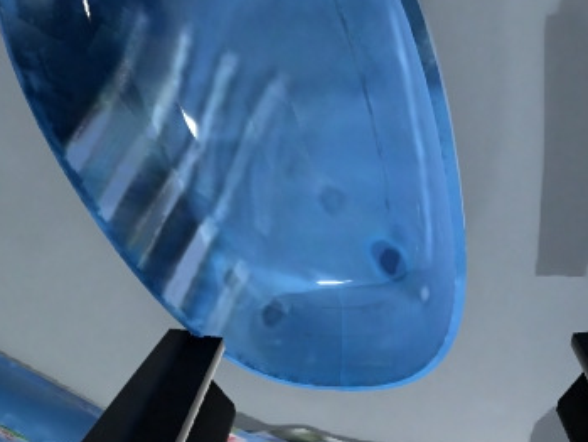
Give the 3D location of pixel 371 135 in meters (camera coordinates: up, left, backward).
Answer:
(0.014, -0.013, -0.083)

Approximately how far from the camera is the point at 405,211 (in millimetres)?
92

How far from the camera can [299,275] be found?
0.374 ft

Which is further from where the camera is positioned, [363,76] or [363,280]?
[363,280]

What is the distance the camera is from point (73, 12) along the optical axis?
0.07 metres

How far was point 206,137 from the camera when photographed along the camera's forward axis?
0.09m

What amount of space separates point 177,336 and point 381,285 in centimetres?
4.4

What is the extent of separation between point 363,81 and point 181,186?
4.1cm

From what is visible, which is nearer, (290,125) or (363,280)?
(290,125)

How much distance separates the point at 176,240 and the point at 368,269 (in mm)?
39

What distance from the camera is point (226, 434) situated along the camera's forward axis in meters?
0.10

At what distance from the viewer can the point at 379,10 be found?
64mm

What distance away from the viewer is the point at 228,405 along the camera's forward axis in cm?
11.1

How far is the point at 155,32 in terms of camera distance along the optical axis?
7.8 cm

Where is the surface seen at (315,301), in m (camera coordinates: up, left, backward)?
(-0.018, -0.005, -0.116)
